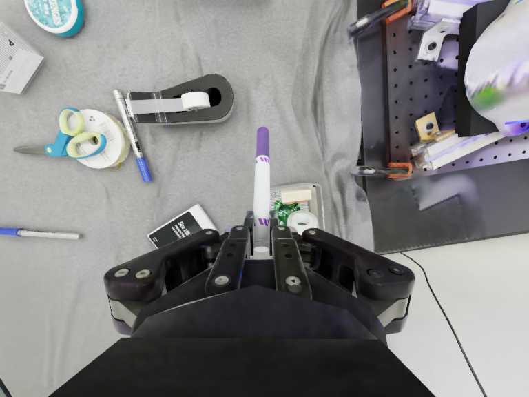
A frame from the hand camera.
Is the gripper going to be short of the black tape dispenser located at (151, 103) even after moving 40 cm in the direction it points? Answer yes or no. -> no
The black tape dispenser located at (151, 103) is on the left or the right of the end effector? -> left
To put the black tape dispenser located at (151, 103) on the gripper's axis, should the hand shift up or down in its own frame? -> up
